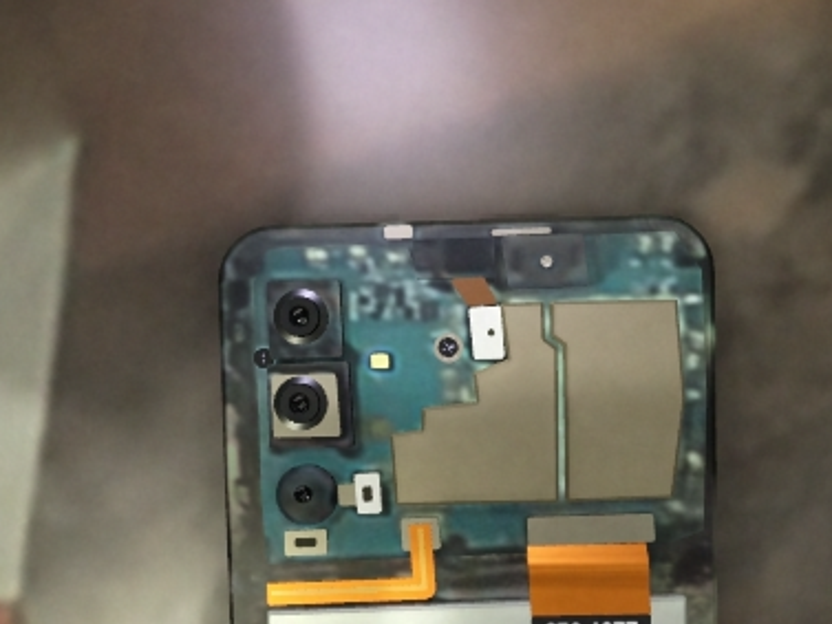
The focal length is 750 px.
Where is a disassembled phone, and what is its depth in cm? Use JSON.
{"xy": [422, 594], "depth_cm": 11.0}
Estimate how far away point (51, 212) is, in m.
0.12
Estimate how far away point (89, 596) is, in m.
0.12
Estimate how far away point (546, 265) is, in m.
0.11
